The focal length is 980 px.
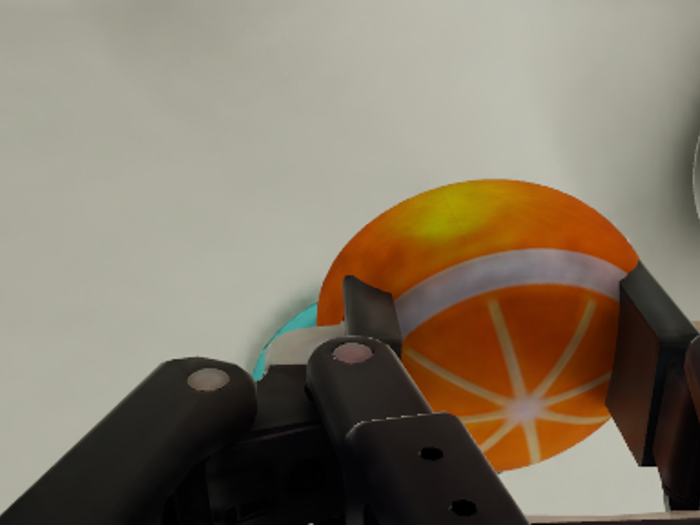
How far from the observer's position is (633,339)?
0.478ft

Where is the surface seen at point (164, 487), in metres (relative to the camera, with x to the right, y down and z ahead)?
(-0.020, 0.024, 0.104)

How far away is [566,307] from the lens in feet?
0.48

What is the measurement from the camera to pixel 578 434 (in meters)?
0.16

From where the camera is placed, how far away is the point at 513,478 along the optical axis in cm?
37.5

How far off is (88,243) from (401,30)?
0.12 metres

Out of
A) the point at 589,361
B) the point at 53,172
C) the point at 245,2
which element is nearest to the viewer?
the point at 589,361

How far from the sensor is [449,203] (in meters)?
0.15

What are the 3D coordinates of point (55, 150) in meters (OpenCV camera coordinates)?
(-0.088, -0.034, 0.291)

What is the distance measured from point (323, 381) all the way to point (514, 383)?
4.3 cm

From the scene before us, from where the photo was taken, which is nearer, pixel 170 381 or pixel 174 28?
pixel 170 381

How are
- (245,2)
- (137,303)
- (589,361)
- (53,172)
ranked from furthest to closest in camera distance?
1. (137,303)
2. (53,172)
3. (245,2)
4. (589,361)

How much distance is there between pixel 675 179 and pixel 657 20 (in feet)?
0.17

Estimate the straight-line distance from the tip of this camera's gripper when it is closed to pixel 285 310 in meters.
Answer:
0.16

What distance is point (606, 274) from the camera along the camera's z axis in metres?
0.15

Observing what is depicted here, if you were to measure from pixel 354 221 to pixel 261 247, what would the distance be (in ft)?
0.10

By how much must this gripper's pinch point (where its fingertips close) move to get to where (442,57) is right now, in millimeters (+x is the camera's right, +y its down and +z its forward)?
(3, -64, 105)

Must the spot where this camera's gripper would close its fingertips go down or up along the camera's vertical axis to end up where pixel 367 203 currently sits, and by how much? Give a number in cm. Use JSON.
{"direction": "up", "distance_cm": 2.4}

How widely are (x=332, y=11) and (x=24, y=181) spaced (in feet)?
0.35

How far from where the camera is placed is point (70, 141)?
290 millimetres

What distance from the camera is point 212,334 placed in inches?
13.07

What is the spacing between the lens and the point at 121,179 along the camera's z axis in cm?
29.7

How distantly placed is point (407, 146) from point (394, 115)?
1.1 centimetres

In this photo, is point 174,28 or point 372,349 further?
point 174,28

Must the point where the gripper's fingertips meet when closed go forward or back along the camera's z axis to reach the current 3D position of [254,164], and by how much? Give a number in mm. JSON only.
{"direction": "forward", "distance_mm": 123}

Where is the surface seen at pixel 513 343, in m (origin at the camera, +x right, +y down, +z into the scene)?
(0.024, 0.012, 0.147)

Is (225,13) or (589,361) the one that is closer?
(589,361)
